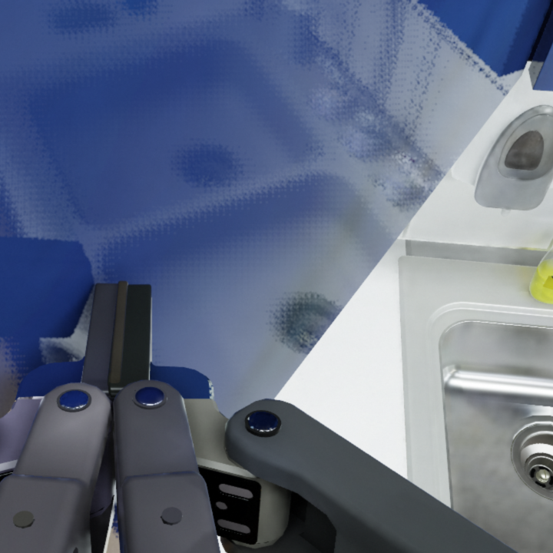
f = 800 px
- sideways and up-down TCP shift to the spot at [344, 138]: Right by 69 mm; up by 2 mm.
- sideways alignment to the spot at [331, 260]: Right by 78 mm.
- the spot at [322, 289] side-to-side offset from the jaws: Right by 77 mm.
- forward distance from the fingertips along the gripper's pointing direction to the spot at [344, 138]: 106 mm.
